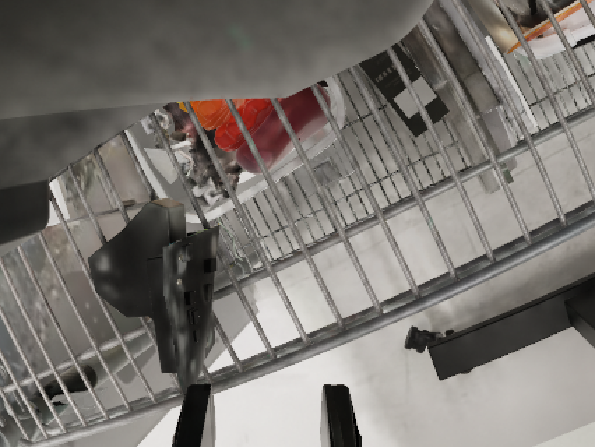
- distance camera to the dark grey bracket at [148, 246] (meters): 0.237
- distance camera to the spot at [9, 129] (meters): 0.145
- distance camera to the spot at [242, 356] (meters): 1.057
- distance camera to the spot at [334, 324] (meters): 0.267
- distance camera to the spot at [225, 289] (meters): 0.258
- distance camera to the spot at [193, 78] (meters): 0.107
